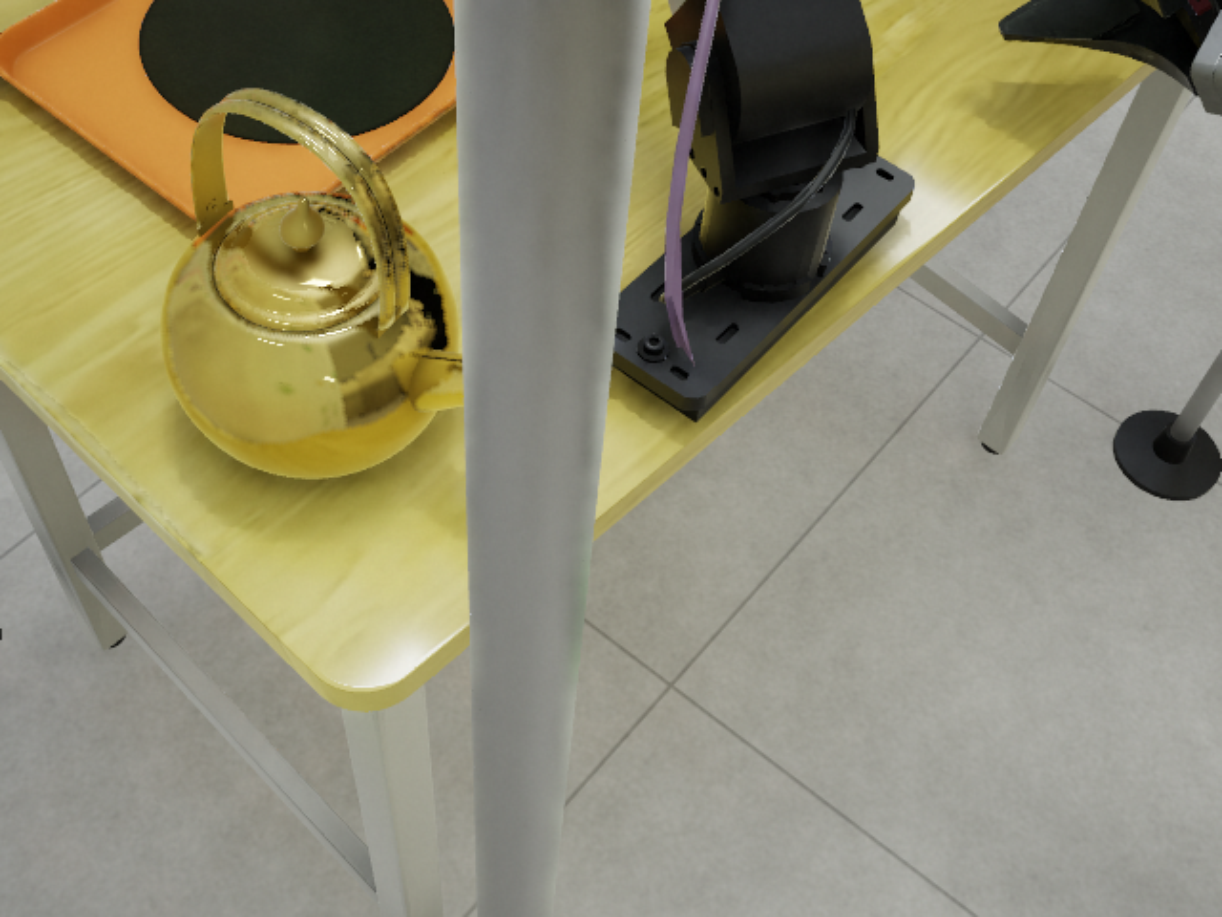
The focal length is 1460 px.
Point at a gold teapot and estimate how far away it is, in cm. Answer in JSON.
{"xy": [337, 415], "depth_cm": 61.7}
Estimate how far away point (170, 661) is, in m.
1.232
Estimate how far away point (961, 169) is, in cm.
82.1
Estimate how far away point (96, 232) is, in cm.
75.1
